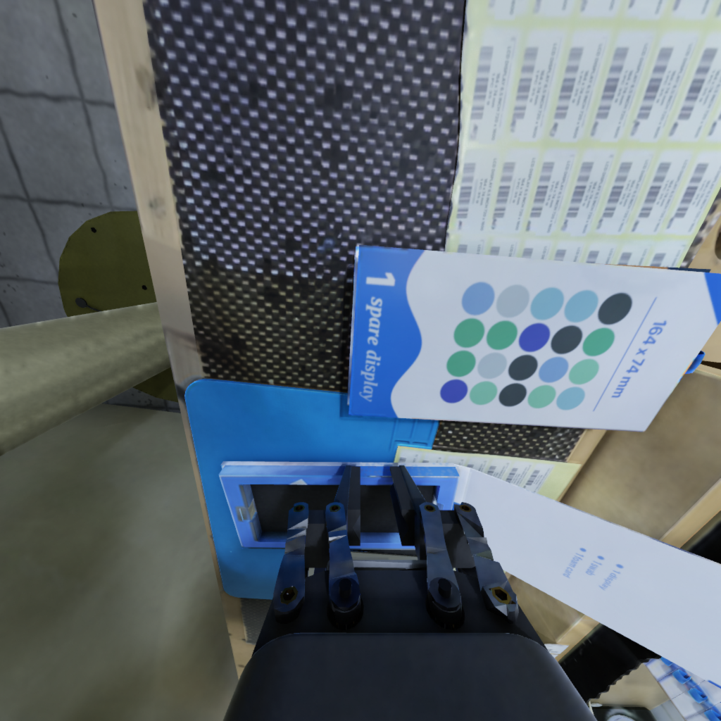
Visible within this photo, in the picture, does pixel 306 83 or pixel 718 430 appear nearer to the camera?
pixel 306 83

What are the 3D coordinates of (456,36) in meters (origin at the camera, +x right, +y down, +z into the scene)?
(0.046, -0.156, 0.109)

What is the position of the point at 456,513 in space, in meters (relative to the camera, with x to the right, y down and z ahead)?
(0.052, 0.083, 0.122)

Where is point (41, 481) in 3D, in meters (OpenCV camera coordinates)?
(-1.116, 0.425, 0.791)

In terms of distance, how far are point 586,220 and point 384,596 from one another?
0.724 feet

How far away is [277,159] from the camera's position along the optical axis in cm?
12.7

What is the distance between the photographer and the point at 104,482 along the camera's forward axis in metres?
0.822

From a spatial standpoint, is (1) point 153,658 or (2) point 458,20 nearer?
(2) point 458,20

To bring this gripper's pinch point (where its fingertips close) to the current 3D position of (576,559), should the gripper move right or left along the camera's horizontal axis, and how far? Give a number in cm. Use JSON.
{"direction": "right", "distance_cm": 15.7}

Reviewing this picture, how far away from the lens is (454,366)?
0.459 ft

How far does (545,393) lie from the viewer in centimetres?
14.7

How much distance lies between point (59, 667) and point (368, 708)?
3.094 ft

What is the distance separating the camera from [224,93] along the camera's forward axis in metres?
0.116

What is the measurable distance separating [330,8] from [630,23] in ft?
0.463

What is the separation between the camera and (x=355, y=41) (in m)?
0.109

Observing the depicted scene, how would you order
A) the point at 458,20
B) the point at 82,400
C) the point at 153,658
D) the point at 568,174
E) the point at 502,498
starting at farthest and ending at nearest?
the point at 153,658, the point at 82,400, the point at 502,498, the point at 568,174, the point at 458,20

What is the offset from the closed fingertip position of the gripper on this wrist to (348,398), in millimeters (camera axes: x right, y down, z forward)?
(-21, -70, -23)

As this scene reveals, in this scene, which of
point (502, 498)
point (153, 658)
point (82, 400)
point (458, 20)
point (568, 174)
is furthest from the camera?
point (153, 658)

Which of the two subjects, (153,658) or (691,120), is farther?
(153,658)

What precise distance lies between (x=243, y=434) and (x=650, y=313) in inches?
11.36

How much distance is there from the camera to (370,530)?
235 mm

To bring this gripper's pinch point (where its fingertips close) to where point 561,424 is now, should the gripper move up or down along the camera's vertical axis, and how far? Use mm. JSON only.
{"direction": "up", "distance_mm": 53}

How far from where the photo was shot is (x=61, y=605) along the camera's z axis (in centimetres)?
54.6

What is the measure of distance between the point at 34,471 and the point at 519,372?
59.16 inches

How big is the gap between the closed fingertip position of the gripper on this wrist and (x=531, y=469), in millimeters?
153

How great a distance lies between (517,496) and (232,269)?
275 mm

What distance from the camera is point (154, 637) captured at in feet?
1.722
